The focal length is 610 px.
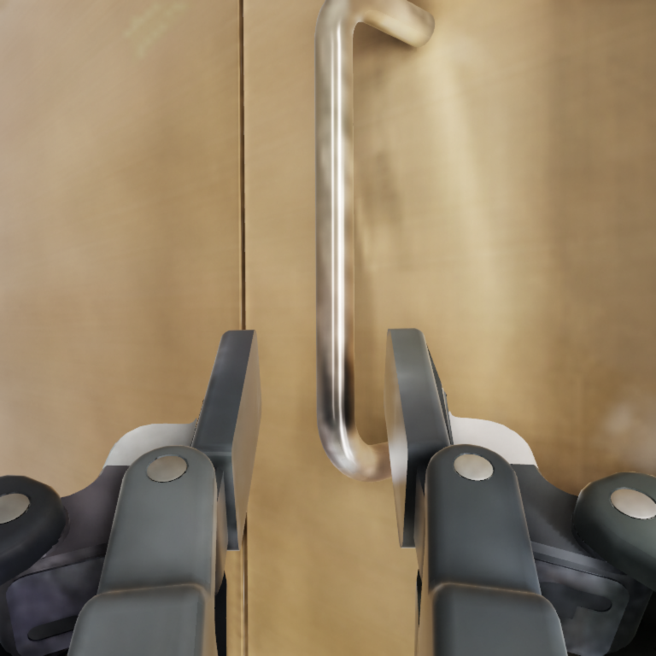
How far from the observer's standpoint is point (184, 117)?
0.232 metres

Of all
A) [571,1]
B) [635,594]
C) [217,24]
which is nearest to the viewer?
[635,594]

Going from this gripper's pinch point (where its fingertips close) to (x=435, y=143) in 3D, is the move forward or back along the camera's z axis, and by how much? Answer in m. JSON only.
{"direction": "forward", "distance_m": 0.019}

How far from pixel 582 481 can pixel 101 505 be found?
0.290ft

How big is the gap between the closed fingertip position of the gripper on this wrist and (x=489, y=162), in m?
0.059

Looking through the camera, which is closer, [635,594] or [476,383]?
[635,594]

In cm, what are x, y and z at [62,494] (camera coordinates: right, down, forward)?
(-14.2, 8.9, 32.7)

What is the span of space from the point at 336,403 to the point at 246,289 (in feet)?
0.287

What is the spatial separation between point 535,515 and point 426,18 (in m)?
0.115

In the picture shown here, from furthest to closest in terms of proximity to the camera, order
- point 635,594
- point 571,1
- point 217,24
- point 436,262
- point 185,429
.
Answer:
1. point 217,24
2. point 436,262
3. point 571,1
4. point 185,429
5. point 635,594

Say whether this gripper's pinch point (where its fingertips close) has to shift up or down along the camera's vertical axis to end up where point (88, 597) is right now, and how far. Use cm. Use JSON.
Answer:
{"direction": "down", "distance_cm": 2.5}

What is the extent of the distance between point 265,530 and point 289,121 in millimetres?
127

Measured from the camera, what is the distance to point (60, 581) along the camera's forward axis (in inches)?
2.94

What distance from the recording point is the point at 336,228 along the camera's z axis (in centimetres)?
12.3

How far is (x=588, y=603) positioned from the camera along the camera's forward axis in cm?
7.6

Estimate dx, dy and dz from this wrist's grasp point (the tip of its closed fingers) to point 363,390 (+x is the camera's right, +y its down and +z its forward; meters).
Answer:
(0.010, 0.008, 0.037)

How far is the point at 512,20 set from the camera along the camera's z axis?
129 mm

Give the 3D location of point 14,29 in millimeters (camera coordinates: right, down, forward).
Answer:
(-198, -189, 386)

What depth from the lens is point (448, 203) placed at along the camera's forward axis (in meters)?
0.141

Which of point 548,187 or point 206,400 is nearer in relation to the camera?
point 206,400

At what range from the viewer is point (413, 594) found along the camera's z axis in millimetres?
150

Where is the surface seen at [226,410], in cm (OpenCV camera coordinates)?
(-1.6, 1.3, 9.6)

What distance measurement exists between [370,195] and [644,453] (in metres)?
0.089

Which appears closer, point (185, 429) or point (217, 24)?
point (185, 429)

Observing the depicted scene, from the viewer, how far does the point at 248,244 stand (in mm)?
200

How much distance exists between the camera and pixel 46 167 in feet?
1.127
